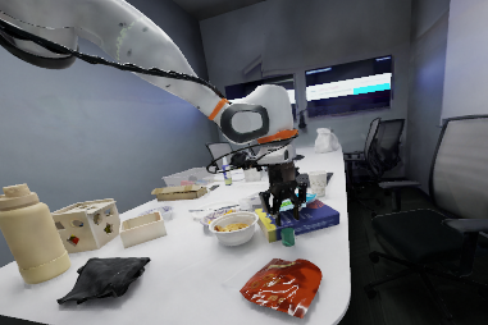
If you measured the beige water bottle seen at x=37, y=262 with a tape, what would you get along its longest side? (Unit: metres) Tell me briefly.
0.208 meters.
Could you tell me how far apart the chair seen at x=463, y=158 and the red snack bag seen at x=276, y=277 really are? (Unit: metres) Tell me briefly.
Somewhere around 1.344 meters.
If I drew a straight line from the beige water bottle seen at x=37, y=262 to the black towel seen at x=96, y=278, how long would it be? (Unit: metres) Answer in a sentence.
I get 0.213 meters.
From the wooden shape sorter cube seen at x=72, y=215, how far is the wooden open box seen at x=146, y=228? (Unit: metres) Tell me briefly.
0.224 meters
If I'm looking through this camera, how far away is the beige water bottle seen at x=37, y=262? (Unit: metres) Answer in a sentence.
The depth is 0.548 meters.
